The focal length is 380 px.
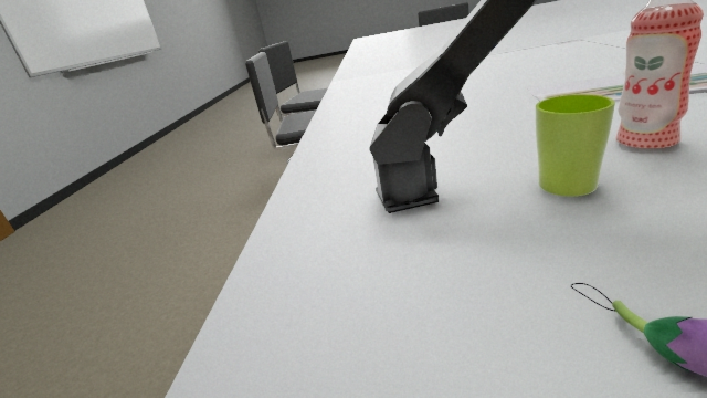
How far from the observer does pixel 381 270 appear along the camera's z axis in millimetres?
357

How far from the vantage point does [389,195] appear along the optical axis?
17.72 inches

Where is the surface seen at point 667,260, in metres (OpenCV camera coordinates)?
(0.250, 0.049, 0.305)

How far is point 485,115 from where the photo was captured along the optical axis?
71.5 cm

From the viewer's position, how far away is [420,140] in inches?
15.56

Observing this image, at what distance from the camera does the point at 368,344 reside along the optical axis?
282 mm

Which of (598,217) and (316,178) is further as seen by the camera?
(316,178)

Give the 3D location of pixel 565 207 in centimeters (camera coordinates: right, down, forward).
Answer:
(21.9, 0.9, 39.7)

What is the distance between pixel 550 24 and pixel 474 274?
177.8 cm

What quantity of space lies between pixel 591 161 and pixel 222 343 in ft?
1.27

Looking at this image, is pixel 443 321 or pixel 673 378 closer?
pixel 673 378

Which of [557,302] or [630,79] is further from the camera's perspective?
[630,79]

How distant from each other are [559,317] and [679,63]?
349 mm

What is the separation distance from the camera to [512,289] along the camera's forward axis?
30.7 cm

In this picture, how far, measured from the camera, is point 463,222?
1.328 feet

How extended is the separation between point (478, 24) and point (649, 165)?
27.1cm

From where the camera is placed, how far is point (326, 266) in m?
0.38
